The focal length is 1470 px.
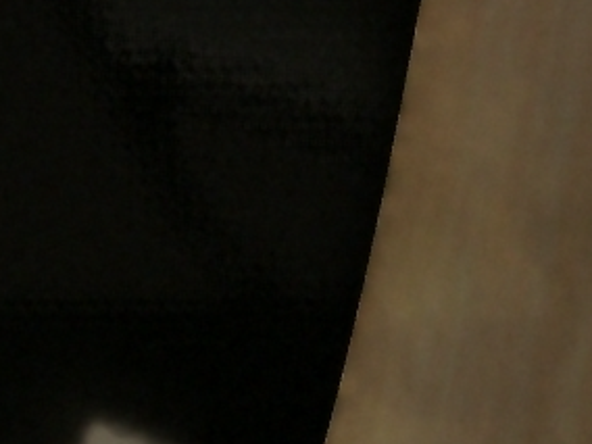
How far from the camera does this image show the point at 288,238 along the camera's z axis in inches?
4.26

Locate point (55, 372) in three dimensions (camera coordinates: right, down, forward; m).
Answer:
(-0.017, 0.011, 0.107)

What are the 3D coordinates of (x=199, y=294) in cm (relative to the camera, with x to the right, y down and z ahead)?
(-0.7, 0.5, 10.8)

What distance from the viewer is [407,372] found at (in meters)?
0.10

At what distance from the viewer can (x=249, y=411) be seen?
10.6cm

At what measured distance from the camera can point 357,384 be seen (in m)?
0.10

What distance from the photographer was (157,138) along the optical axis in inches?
4.30

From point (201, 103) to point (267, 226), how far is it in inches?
0.41

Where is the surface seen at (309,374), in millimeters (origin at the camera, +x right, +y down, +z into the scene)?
(1, 11, 107)

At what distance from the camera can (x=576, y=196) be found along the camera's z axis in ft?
0.33

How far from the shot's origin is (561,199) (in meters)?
0.10

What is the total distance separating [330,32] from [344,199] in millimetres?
13

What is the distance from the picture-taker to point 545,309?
100 millimetres

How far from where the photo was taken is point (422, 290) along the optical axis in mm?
100
